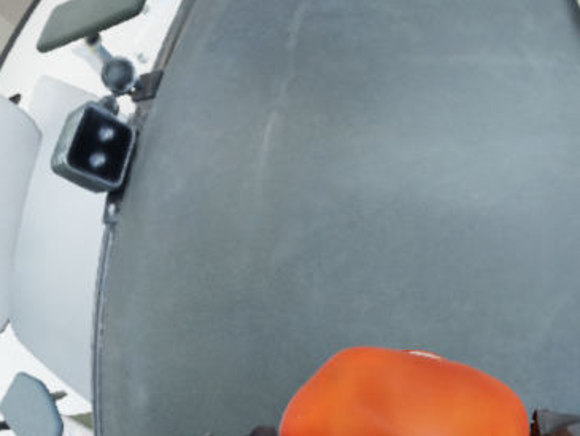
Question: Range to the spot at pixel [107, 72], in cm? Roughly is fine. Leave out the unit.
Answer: 22

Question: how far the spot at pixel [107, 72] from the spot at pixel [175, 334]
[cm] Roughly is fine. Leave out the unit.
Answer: 18

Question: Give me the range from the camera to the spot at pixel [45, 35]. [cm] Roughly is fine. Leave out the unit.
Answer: 47

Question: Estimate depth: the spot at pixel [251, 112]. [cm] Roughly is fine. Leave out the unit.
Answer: 20

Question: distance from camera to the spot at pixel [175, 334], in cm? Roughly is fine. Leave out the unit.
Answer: 18

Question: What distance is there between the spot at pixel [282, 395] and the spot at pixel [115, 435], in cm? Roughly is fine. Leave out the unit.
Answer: 12

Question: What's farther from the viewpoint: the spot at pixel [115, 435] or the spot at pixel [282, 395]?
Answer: spot at pixel [115, 435]

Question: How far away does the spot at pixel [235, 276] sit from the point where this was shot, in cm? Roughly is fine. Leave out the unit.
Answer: 18

